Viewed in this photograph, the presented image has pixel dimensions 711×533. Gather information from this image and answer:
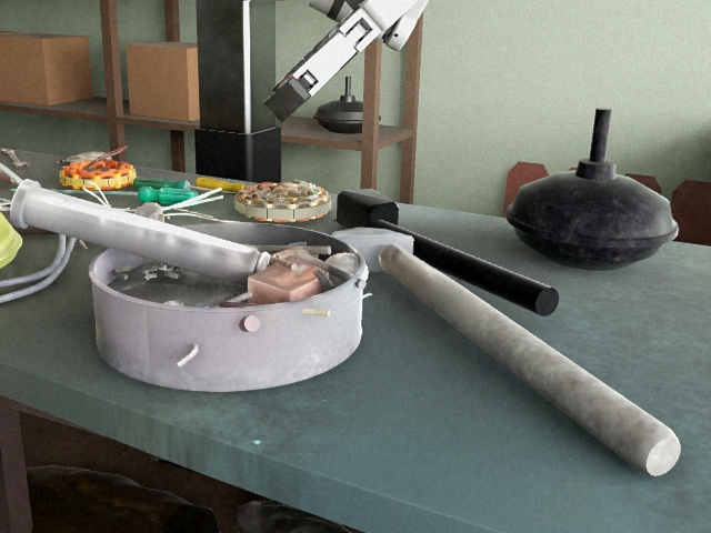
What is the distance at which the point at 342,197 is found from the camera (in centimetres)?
101.2

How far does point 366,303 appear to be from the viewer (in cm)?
78.4

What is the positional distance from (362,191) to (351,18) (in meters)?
0.215

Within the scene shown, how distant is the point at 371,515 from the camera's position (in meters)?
0.494

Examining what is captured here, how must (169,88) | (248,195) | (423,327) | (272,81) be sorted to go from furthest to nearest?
1. (169,88)
2. (272,81)
3. (248,195)
4. (423,327)

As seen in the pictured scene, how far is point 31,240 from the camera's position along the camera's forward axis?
94.5cm

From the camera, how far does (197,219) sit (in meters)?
1.052

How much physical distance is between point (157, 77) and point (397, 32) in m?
1.742

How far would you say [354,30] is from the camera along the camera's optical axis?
0.940 m

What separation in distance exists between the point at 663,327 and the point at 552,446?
10.55 inches

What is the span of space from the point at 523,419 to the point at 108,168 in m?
0.880

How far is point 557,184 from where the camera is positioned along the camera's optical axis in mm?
896

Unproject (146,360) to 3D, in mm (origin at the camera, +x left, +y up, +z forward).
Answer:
(160, -72, 604)

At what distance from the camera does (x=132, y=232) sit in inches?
26.78

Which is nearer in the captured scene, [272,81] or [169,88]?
[272,81]

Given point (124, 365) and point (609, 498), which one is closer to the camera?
point (609, 498)

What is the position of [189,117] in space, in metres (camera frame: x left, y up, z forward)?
(0.563, 0.507, 2.684)

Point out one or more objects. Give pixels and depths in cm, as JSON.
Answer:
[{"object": "large green screwdriver", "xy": [159, 195], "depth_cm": 111.1}, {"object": "black rounded vessel", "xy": [616, 234], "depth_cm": 84.3}, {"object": "orange copper motor stator", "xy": [117, 172], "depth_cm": 118.9}, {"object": "light grey tube", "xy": [214, 258], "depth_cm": 68.3}, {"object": "grey sledge hammer", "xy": [618, 422], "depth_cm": 52.0}, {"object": "black mallet", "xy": [384, 215], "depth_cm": 96.1}]
